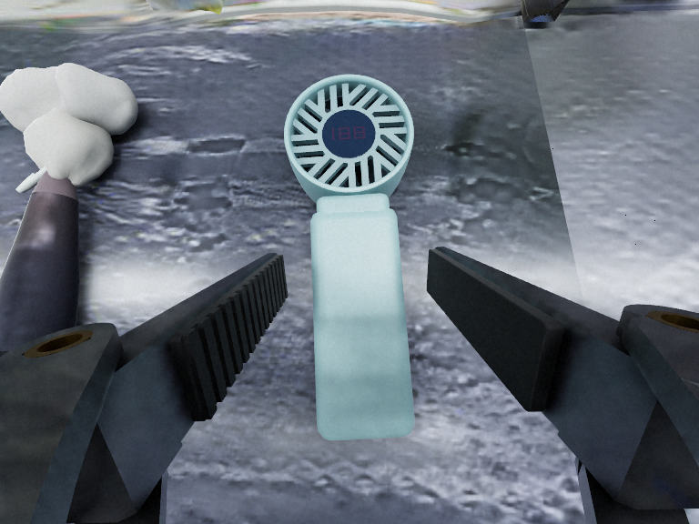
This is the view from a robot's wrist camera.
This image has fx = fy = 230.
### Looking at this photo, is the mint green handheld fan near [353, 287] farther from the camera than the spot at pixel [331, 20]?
no

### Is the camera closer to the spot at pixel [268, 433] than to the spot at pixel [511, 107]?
yes

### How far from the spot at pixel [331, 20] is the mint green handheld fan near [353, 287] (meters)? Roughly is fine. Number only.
0.21

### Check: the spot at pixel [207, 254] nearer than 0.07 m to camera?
no

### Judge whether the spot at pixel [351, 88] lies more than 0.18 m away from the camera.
no

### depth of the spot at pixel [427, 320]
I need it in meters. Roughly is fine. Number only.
0.13

